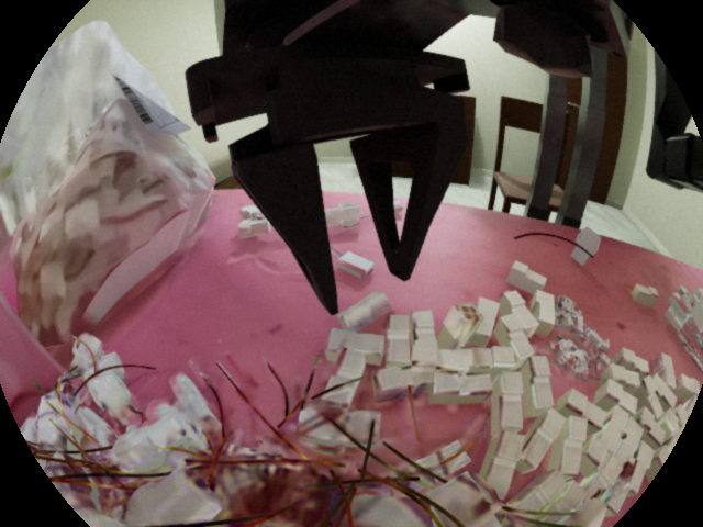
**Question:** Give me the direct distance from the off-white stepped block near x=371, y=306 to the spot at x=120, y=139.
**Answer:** 195 mm

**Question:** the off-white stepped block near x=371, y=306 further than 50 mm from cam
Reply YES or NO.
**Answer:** YES

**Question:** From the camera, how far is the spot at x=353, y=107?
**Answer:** 62 mm

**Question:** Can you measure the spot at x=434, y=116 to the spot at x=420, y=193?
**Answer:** 31 mm

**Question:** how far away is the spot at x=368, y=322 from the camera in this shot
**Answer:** 118 mm

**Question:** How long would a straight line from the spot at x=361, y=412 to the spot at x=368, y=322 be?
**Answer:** 46 mm

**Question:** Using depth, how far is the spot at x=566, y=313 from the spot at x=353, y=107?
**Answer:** 146 mm

